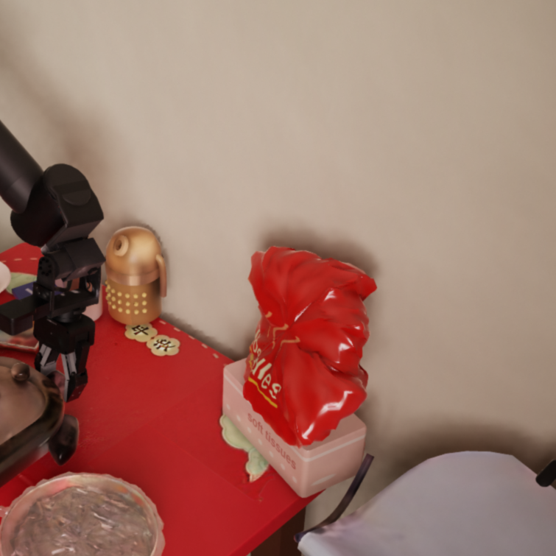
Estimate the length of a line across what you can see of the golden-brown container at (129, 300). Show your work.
True span ≈ 9.5 cm
Opposite edges: (107, 300), (162, 300)
Apparent span = 162 − 107 = 55 px
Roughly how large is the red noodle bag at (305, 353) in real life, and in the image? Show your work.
True span ≈ 26.8 cm
Opposite edges: (297, 446), (314, 253)
Apparent span = √((314 − 297)² + (446 − 253)²) = 194 px
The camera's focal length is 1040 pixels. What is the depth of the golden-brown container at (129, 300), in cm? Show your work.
Distance from the camera = focal length × true span / apparent span = 1040 × 9.5 / 55 = 179.6 cm
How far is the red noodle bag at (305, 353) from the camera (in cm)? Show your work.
Distance from the camera = focal length × true span / apparent span = 1040 × 26.8 / 194 = 143.7 cm
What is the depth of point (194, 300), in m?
1.81
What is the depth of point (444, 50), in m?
1.25
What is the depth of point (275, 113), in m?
1.48
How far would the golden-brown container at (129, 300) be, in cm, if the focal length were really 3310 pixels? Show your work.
Distance from the camera = focal length × true span / apparent span = 3310 × 9.5 / 55 = 571.7 cm
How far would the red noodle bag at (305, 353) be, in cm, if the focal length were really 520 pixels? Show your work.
Distance from the camera = focal length × true span / apparent span = 520 × 26.8 / 194 = 71.8 cm
